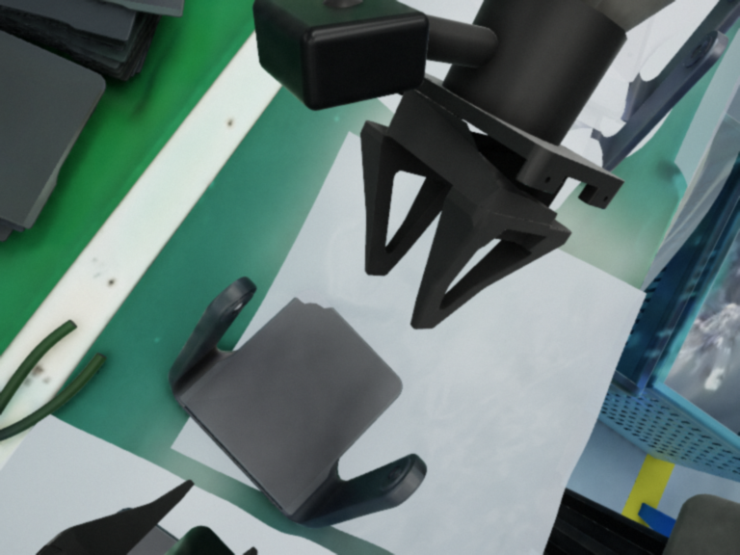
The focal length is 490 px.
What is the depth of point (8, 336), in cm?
41.1
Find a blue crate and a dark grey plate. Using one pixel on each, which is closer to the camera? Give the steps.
Blue crate: at (699, 418), depth ≈ 81.2 cm
Dark grey plate: at (304, 356), depth ≈ 42.7 cm
Depths: 42.7 < 81.2
Answer: dark grey plate
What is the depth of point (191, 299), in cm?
42.9
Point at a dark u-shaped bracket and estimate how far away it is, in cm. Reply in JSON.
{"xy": [199, 349], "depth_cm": 35.4}
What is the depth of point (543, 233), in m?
0.20
